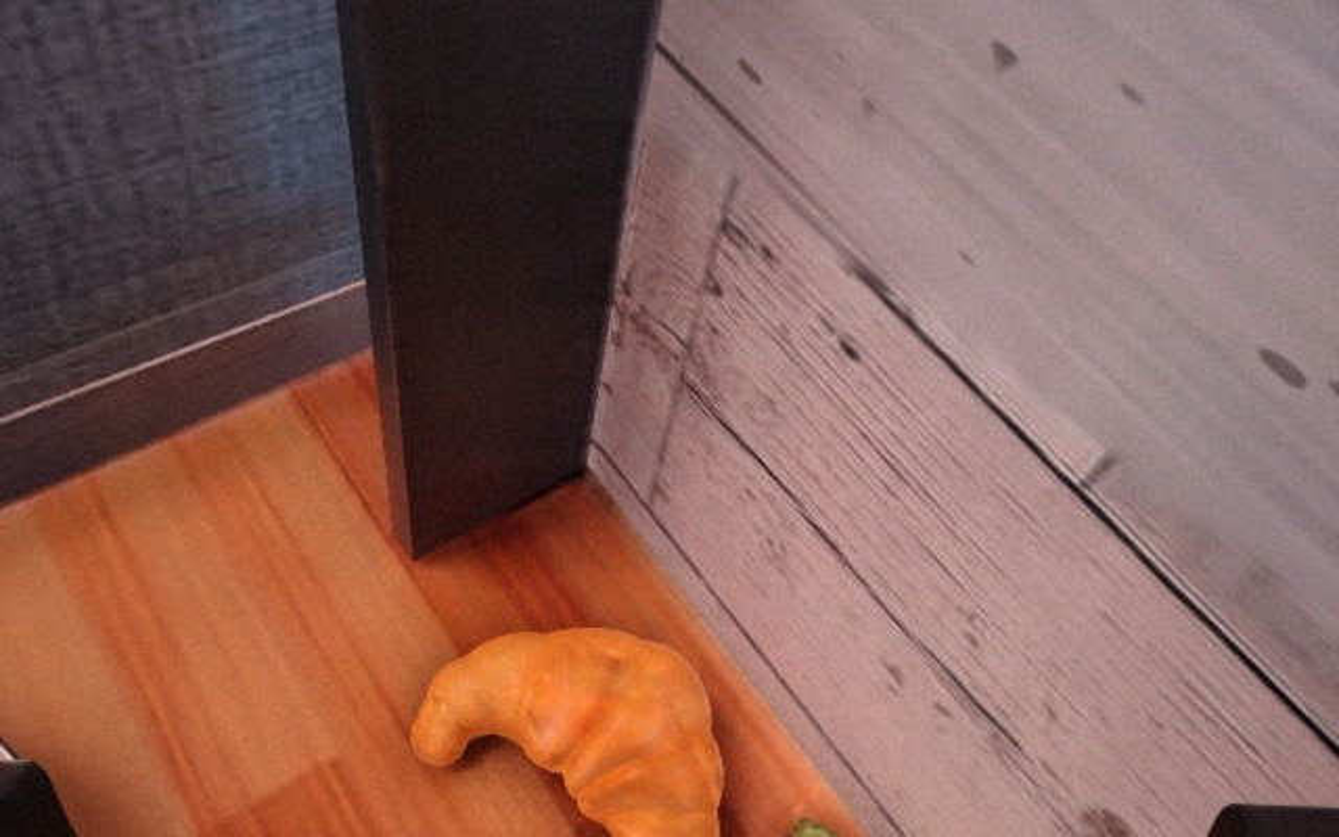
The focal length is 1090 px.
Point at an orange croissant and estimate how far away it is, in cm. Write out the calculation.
Pixel: (660, 783)
Endpoints: (448, 665), (723, 773)
Size in pixels = √((723 - 448)² + (773 - 665)²) = 295 px
Actual size ≈ 5.8 cm
Distance = focal length · actual size / size in pixels = 1090 · 5.8 / 295 = 21.4 cm
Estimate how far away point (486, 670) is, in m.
0.214
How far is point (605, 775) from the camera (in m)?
0.203
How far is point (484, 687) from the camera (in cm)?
21.3
